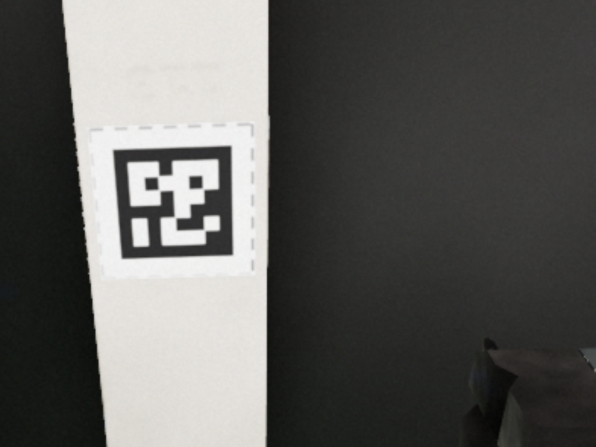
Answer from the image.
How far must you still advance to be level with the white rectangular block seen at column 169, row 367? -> Approx. 5.8 centimeters
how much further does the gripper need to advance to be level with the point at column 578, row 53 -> Approx. 9.2 centimeters
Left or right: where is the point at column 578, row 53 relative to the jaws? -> Right
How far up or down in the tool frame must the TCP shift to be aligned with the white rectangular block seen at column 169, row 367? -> Down: 3.1 centimeters
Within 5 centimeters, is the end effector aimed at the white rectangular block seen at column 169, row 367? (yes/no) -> Yes
